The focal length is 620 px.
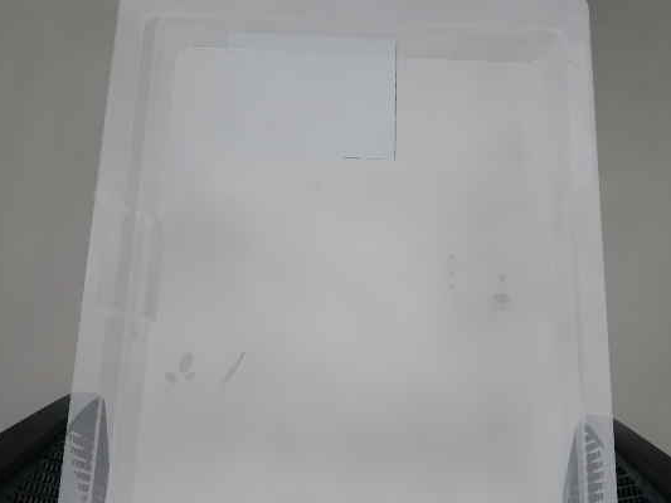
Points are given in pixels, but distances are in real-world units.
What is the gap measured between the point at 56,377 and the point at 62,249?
0.041 m

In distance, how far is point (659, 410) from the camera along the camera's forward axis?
193 millimetres

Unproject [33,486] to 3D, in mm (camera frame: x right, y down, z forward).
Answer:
(-44, 34, 92)

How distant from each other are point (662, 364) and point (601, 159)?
71 millimetres

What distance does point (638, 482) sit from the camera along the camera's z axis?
93mm

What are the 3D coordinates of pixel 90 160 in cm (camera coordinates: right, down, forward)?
(-8.2, -3.0, 20.9)

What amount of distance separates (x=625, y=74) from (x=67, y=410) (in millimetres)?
207

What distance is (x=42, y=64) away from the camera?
0.710ft

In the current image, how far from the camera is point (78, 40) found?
0.218 meters

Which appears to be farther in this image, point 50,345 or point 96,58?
point 96,58

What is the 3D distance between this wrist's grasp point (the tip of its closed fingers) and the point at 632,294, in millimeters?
129

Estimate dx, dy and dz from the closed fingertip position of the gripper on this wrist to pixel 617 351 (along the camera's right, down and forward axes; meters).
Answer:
(0.090, -0.005, 0.078)

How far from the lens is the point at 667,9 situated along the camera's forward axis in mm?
223

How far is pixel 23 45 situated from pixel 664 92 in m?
0.226

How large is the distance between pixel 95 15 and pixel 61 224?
0.076m

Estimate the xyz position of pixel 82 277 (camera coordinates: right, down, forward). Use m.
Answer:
(-0.081, 0.008, 0.201)

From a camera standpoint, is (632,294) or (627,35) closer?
(632,294)

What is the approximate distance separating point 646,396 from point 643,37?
5.05 inches

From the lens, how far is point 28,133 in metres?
0.211

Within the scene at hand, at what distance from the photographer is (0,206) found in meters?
0.205

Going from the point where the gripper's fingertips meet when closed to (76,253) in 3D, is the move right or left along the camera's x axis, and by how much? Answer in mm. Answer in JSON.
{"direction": "left", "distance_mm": 85}

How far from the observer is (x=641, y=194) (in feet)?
0.683

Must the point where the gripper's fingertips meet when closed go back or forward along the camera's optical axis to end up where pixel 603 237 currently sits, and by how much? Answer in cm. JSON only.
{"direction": "forward", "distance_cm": 8.6}

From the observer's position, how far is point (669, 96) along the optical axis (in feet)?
0.709
